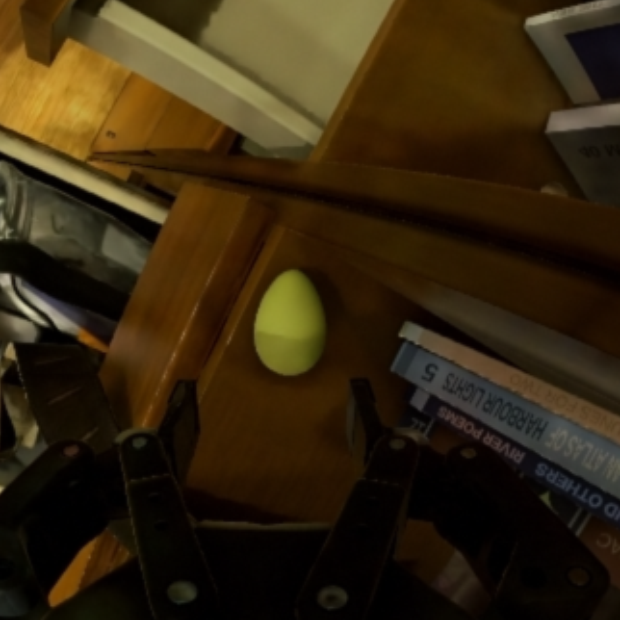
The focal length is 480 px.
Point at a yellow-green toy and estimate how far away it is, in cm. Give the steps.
Position in the image: (280, 334)
Edge pixels: (289, 269), (289, 375)
Size in the image = 375 - 269 = 106 px
Real size ~ 5.2 cm
Distance = focal length * real size / size in the image = 480 * 5.2 / 106 = 23.5 cm
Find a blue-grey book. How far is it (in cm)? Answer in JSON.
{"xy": [530, 422], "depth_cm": 22.3}
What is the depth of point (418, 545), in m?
0.423
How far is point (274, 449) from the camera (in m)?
0.289
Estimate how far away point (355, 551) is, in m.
0.080
